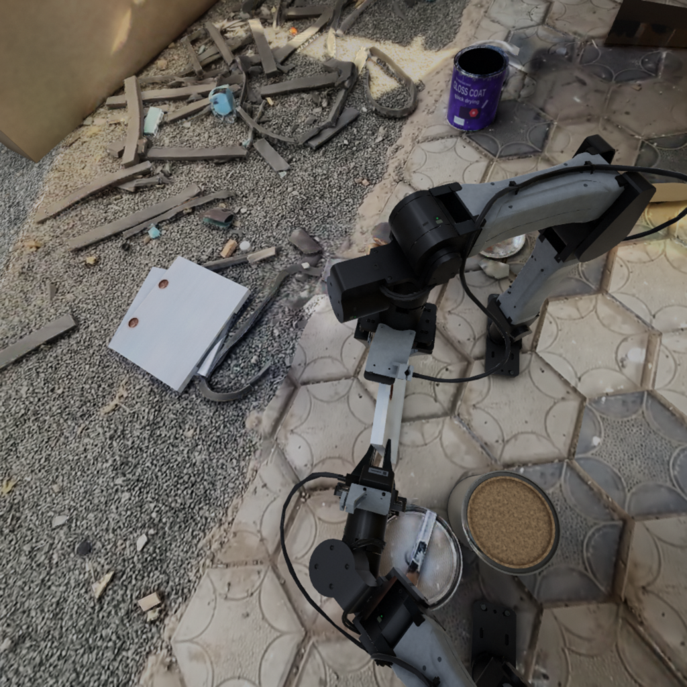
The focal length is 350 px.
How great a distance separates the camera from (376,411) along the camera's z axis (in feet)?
1.747

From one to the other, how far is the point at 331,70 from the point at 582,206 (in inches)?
48.52

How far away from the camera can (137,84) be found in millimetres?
1336

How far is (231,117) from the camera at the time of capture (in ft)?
4.010

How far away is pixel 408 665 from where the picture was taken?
1.177ft

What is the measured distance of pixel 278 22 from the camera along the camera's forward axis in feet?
4.648

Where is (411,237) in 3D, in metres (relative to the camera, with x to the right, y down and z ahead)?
(0.066, -0.103, 0.345)

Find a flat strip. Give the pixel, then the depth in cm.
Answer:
(222, 45), 136.0 cm

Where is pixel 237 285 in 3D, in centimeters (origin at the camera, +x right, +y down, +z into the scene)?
(-27.5, -15.1, 92.2)

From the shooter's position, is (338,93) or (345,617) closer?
(345,617)

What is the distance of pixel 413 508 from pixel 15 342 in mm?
1135

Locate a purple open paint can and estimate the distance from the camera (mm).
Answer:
[484, 68], 1020 mm

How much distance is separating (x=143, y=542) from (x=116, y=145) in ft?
4.209

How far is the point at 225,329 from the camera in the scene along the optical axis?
2.990 feet

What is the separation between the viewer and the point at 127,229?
3.613 feet

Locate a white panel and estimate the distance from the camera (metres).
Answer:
(184, 293), 0.939 metres

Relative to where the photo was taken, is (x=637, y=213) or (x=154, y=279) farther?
(x=154, y=279)

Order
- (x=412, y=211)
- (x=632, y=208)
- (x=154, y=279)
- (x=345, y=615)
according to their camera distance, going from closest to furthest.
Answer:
(x=412, y=211) → (x=632, y=208) → (x=345, y=615) → (x=154, y=279)

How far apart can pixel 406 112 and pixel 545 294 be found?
0.881 metres

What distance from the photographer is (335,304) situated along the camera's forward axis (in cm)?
41.3
